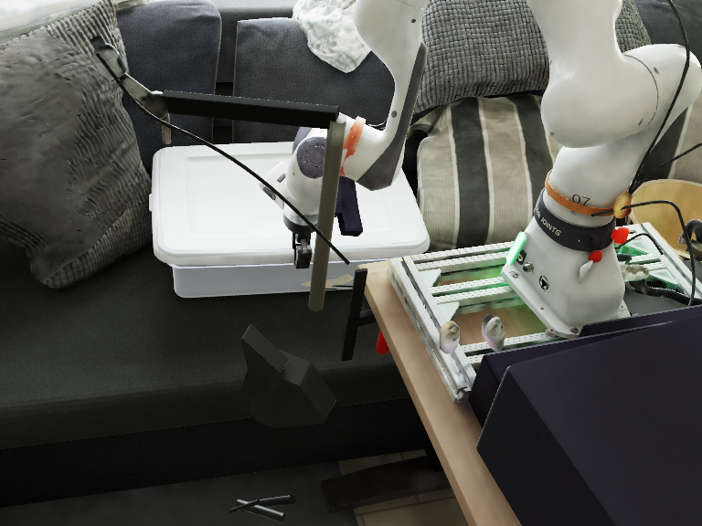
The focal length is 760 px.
Depth to the spot at (506,309), please.
Answer: 128 cm.
Now find how far the spot at (3,440) is from the spot at (506,309).
Answer: 96 cm.
Work out how far the spot at (289,189) is from the camera's viewpoint.
Answer: 128 cm.
Estimate the distance from the camera to the gray pillow at (8,176).
Answer: 144 cm.
From the camera, how far is the spot at (3,440)?
Answer: 140 cm.
What's the depth of the spot at (697,198) in this frame?
Answer: 186 cm.
